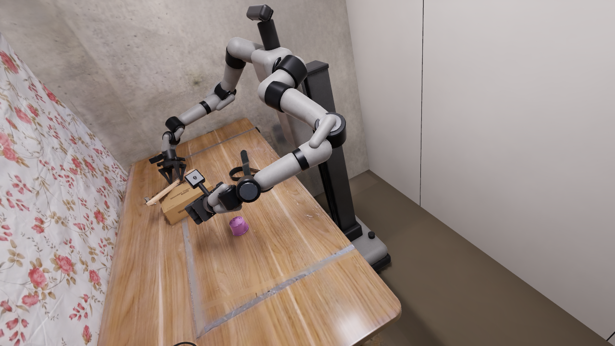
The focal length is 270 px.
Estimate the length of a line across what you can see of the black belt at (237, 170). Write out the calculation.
Actual size: about 10.3 cm
Opposite edges: (230, 176), (248, 162)
Size in the image = sqrt((248 - 230)^2 + (176 - 162)^2) = 23 px
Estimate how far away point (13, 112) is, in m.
0.890
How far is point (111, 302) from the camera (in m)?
0.834
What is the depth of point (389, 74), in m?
1.640
